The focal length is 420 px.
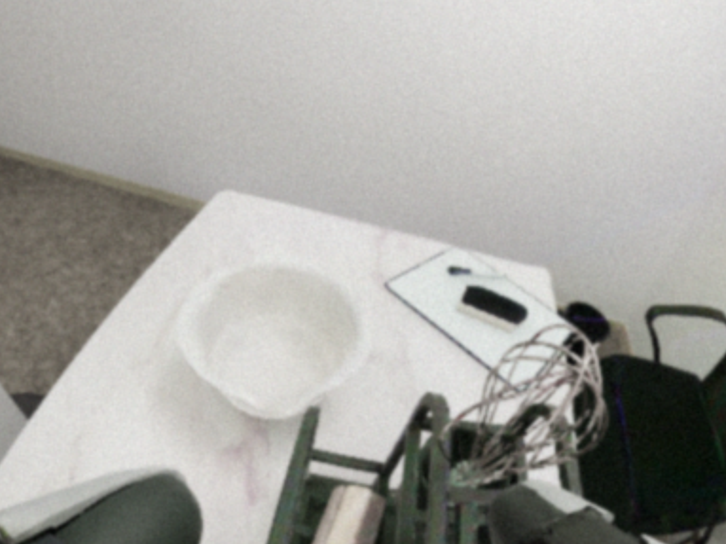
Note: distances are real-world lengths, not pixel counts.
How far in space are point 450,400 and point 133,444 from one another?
41.7cm

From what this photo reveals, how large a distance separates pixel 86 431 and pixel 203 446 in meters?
0.155

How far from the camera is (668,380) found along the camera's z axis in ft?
3.239

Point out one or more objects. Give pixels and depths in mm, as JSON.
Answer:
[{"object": "whisk", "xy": [472, 474], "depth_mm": 240}, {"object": "white mixing bowl", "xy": [260, 349], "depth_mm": 556}, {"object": "pink-handled brush", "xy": [353, 522], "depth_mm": 299}]

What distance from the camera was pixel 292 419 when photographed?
49.9 centimetres

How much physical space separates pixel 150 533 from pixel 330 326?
0.471 metres

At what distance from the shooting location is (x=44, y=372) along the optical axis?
3.731 ft

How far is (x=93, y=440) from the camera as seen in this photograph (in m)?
0.410

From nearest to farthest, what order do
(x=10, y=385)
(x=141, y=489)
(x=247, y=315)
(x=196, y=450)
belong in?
(x=141, y=489)
(x=196, y=450)
(x=247, y=315)
(x=10, y=385)

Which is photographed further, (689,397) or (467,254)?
(689,397)

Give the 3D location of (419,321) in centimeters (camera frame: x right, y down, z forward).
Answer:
(9.1, 7.9, 67.1)

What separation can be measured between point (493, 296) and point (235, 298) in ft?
1.415

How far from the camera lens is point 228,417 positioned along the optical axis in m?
0.483

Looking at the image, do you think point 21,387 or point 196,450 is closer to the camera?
point 196,450

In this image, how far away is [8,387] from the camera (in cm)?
104.5

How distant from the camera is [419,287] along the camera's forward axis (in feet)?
2.385

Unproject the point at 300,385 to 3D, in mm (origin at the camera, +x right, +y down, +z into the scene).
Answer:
(-81, 148, 531)

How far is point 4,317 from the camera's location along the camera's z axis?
4.081ft
